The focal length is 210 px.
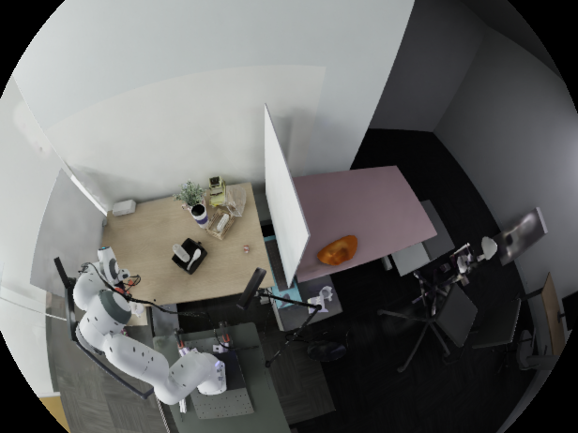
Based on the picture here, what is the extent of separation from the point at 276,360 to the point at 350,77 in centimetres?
209.1

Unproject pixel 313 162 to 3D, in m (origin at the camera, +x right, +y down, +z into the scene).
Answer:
(0.184, -0.398, 1.528)

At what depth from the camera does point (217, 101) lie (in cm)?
90.9

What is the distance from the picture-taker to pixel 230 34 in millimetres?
633

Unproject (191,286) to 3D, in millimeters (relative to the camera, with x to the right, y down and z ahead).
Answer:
(-539, 390, 1055)

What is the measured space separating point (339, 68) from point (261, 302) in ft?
5.87

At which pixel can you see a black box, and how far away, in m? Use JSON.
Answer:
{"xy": [191, 248], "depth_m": 1.157}

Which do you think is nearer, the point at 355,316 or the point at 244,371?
the point at 244,371

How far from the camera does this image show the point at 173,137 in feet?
3.25

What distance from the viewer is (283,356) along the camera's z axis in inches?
59.89

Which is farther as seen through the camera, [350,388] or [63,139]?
[350,388]

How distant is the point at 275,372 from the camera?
4.723 ft

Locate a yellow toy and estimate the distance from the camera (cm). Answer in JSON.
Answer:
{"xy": [218, 182], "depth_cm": 131.4}

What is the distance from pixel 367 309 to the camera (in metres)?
1.79

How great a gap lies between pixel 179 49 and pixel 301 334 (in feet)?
6.83

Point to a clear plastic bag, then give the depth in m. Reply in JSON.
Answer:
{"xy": [236, 204], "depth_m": 1.254}

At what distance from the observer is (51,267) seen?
0.57 metres

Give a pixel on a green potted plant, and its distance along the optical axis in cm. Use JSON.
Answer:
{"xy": [189, 199], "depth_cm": 119.9}

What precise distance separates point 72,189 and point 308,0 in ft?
5.49

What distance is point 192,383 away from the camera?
19.05 inches

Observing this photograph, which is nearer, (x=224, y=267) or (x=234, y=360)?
(x=234, y=360)
